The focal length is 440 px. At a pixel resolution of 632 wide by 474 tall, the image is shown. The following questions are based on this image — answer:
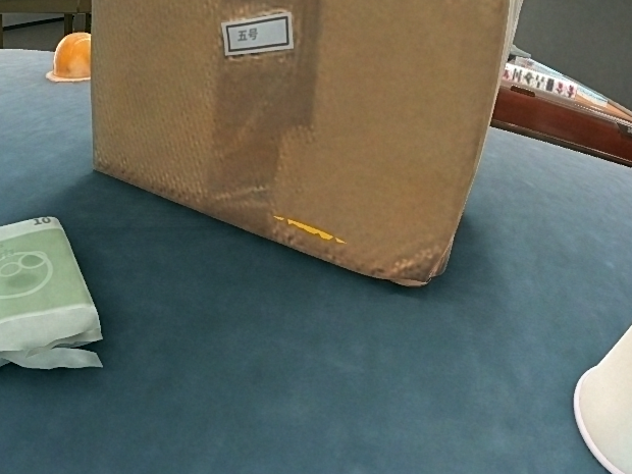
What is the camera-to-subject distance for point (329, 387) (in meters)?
0.16

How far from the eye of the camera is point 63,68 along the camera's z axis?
45.6 cm

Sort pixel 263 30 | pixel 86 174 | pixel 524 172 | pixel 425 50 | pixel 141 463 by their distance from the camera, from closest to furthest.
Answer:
pixel 141 463, pixel 425 50, pixel 263 30, pixel 86 174, pixel 524 172

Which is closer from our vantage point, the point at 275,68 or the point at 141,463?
the point at 141,463

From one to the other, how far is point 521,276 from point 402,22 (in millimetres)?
164

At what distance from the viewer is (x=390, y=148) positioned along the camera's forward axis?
7.27 inches

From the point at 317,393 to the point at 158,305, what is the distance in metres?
0.08

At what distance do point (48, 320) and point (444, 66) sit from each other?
0.576ft

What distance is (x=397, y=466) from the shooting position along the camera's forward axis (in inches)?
5.24

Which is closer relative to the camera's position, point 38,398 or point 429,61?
point 38,398

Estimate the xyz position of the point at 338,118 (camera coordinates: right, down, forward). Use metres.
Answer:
(0.011, -0.052, 0.189)

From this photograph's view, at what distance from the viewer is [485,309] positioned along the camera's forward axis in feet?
0.70

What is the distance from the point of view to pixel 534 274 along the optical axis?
0.25m

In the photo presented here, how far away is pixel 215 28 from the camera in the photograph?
0.19 metres

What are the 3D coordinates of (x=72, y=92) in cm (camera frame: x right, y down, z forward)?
(-27.3, -16.0, 42.1)

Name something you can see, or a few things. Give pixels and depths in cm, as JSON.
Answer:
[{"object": "pack", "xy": [35, 292], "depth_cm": 13.8}, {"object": "cardboard box", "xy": [227, 109], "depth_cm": 20.9}]

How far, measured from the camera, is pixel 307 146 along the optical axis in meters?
0.20

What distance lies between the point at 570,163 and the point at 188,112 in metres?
0.46
